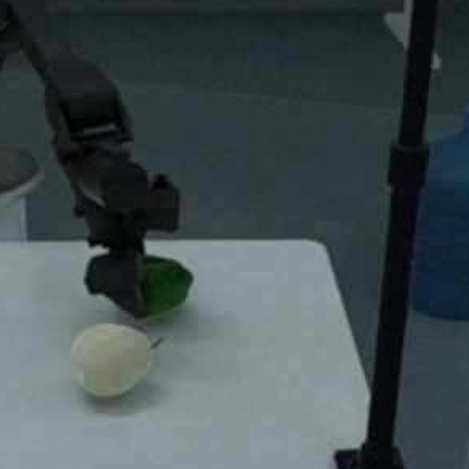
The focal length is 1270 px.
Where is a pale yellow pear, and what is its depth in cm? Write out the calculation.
Pixel: (111, 373)
Endpoints: (72, 348), (145, 371)
Size in pixels = √((145 − 72)² + (371 − 348)²) = 77 px
Real size ≈ 8.0 cm
Distance = focal length × real size / size in pixels = 1270 × 8.0 / 77 = 131.9 cm
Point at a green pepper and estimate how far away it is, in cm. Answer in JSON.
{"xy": [168, 284], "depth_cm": 145.1}
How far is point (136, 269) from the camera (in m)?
1.373
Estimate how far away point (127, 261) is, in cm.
137.1
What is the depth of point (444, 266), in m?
3.002
